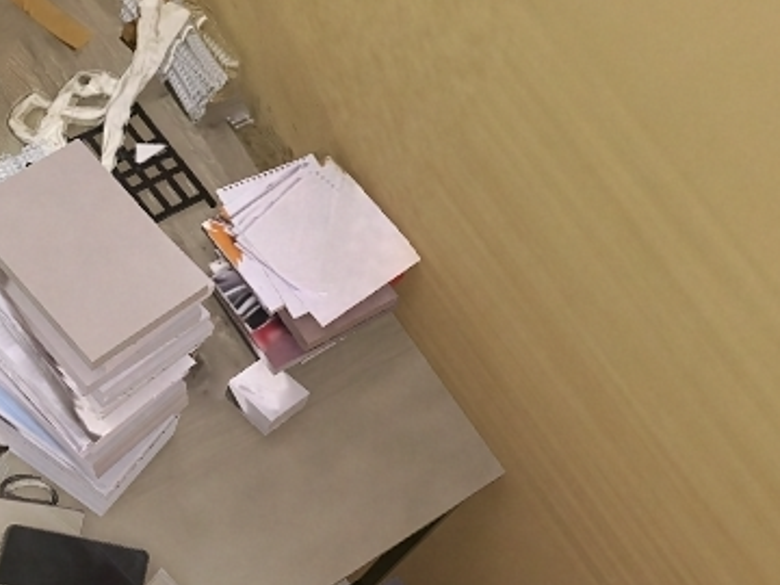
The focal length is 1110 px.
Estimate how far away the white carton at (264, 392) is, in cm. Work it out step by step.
Real size ≈ 9.0 cm
Opposite edges: (242, 370), (290, 418)
Size in pixels = √((290 − 242)² + (418 − 370)²) = 68 px
Distance = focal length × real size / size in pixels = 1110 × 9.0 / 68 = 146.9 cm
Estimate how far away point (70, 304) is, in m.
1.04
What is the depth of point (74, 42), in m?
1.63
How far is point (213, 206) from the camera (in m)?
1.59
